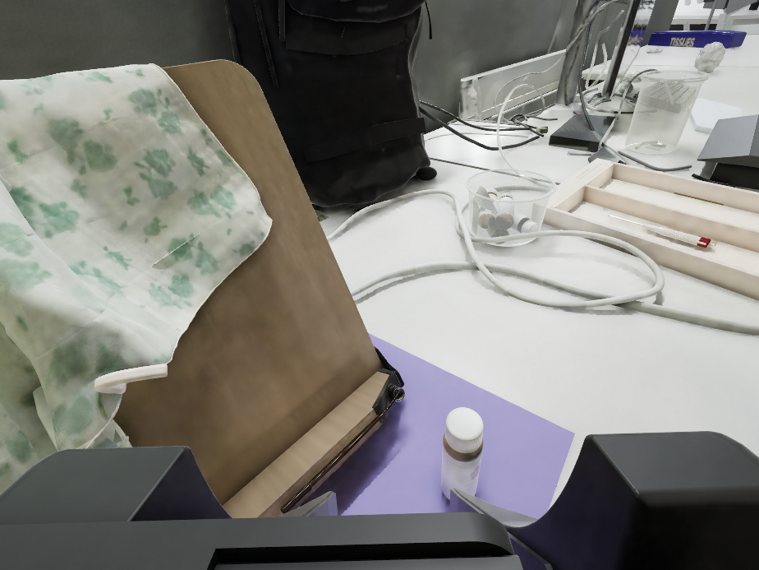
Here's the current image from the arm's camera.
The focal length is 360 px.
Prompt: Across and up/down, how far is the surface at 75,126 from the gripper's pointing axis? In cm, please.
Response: 14.7 centimeters left and 14.1 centimeters up

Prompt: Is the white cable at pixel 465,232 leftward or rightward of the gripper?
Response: right

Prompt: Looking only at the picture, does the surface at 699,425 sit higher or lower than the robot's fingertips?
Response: higher

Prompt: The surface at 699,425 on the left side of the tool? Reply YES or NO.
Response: NO

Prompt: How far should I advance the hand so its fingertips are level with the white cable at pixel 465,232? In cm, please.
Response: 36.8 centimeters

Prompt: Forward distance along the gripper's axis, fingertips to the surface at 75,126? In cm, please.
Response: 7.8 centimeters

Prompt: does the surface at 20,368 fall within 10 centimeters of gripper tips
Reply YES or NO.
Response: NO

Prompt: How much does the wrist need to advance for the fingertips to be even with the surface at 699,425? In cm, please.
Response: 11.6 centimeters

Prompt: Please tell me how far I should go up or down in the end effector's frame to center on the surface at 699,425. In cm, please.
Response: 6.7 centimeters down

